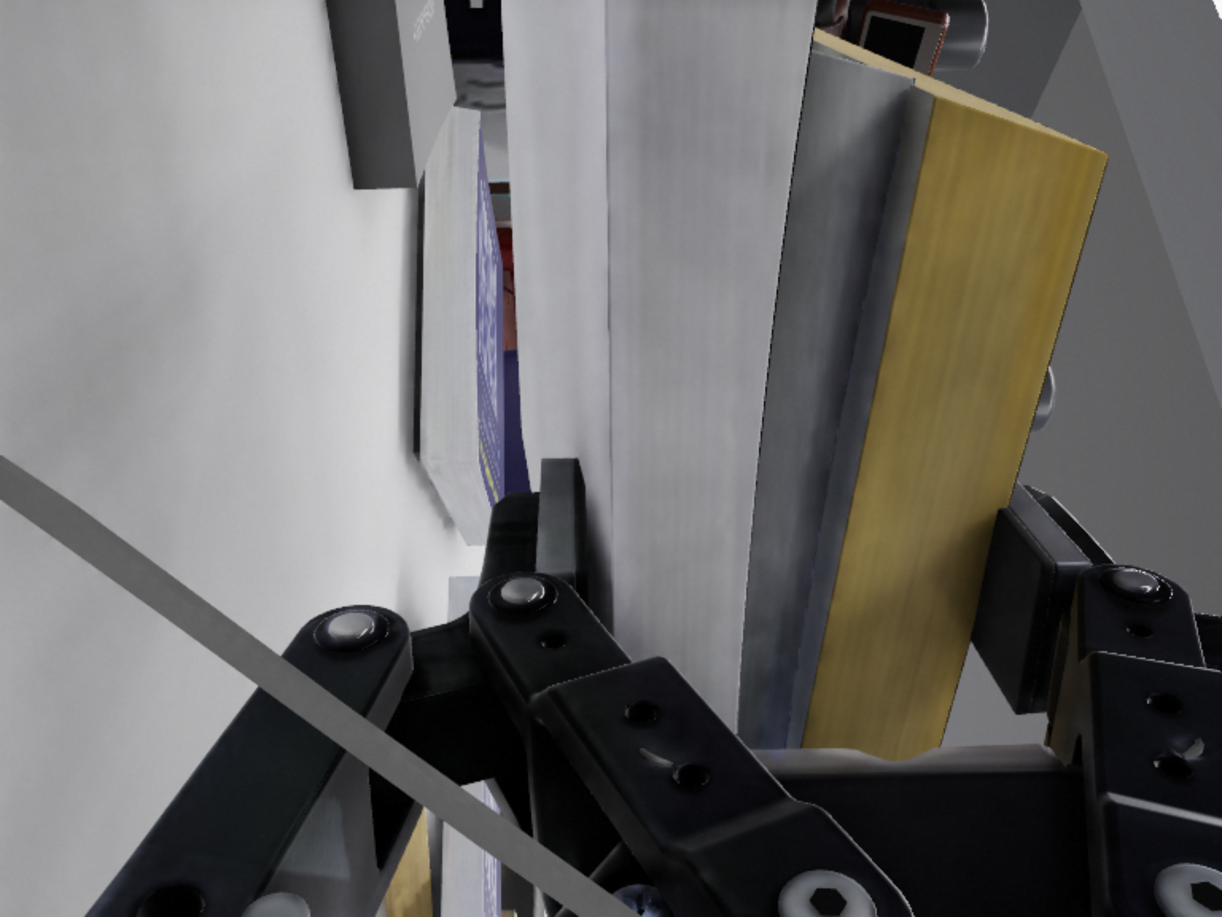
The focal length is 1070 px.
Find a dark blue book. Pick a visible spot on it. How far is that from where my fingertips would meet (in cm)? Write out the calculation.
Where the fingertips would meet: pixel (755, 499), depth ~ 17.1 cm
Dark blue book: pixel (470, 236), depth ~ 63.2 cm
Ahead = object depth - fingertip depth = 63.2 - 17.1 = 46.1 cm
Right of the fingertips ~ -10.6 cm
Down from the fingertips ~ -13.8 cm
Distance = sqrt(ahead**2 + right**2 + down**2) = sqrt(46.1**2 + (-10.6)**2 + (-13.8)**2) = 49.3 cm
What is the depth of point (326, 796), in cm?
9.4
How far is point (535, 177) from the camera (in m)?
0.21
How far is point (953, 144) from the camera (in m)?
0.12
